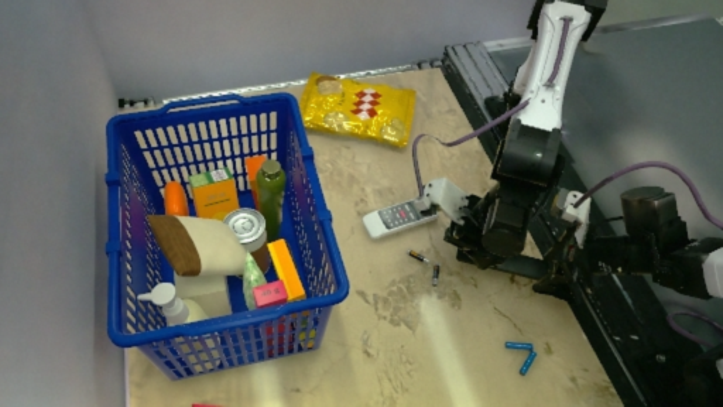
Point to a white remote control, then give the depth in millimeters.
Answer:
(390, 219), 1051 millimeters

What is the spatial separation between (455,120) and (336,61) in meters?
0.313

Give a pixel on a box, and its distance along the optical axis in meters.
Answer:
(278, 246), 0.835 meters

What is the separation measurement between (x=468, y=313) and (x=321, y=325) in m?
0.270

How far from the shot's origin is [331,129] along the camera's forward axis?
1175 mm

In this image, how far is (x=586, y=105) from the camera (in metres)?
1.286

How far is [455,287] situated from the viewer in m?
0.992

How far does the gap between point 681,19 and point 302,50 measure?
0.979 m

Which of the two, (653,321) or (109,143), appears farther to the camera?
(653,321)

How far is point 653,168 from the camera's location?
3.860 ft

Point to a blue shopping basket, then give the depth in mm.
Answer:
(297,151), 925 mm

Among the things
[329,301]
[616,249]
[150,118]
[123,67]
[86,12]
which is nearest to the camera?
[329,301]

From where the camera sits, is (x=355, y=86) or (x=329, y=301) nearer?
(x=329, y=301)

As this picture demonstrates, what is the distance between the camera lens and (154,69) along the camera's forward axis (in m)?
1.236

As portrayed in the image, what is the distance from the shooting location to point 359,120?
117.9 centimetres

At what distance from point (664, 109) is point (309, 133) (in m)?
0.775

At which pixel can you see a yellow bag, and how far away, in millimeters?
[384, 125], 1182 millimeters

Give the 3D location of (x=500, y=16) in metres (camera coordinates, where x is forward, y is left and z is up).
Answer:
(1.378, -0.325, 0.437)

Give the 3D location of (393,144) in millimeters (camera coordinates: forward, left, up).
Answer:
(1174, -63, 117)

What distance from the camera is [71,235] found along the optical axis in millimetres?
740

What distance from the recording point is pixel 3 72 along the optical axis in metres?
0.609
